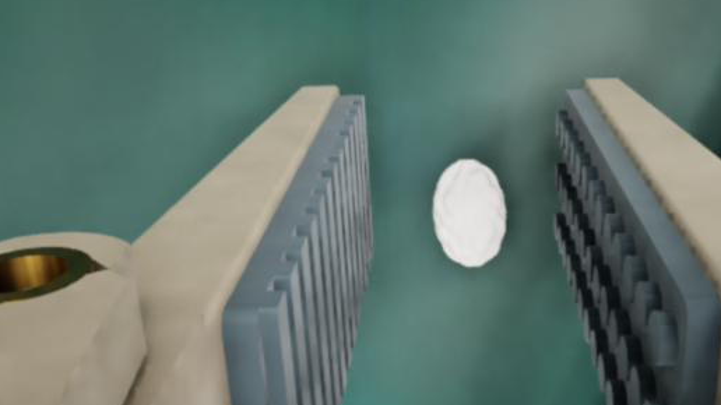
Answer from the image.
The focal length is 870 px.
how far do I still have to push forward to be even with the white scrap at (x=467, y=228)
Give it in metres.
Close to 0.009 metres.
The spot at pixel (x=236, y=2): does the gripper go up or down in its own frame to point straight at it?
Go up.
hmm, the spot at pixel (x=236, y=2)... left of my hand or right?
Left, no doubt.
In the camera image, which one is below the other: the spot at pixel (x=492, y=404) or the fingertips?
The spot at pixel (x=492, y=404) appears below the fingertips in the camera image.
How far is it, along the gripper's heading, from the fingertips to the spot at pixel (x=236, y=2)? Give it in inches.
I'd say 0.6 inches.
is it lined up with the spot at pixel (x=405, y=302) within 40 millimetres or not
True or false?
True.
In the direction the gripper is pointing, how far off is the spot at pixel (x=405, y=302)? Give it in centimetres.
1.1 centimetres forward.
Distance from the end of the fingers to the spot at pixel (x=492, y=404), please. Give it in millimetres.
The spot at pixel (x=492, y=404) is 39 millimetres away.
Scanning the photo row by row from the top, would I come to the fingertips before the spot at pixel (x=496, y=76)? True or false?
False.
